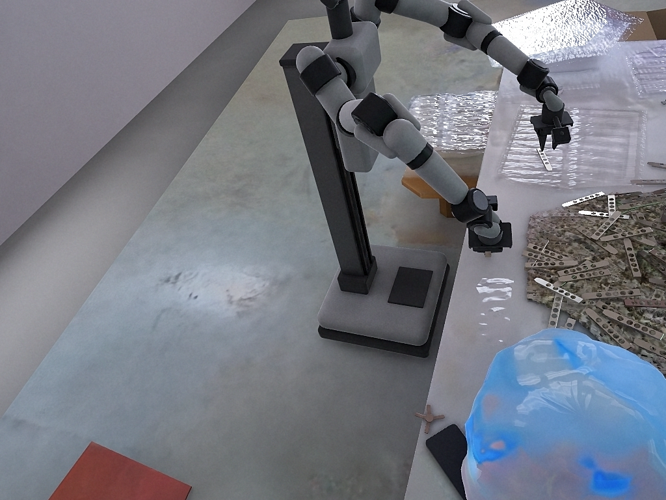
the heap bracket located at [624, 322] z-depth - 1.05 metres
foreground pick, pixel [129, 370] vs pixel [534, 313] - Pixel [534, 313]
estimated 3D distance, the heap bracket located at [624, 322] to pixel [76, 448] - 2.09 metres
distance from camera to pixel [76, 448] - 2.02 metres
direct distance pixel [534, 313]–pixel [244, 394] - 1.32 metres
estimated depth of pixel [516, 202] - 1.40 metres
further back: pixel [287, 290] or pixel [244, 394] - Pixel [287, 290]
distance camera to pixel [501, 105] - 1.76 metres
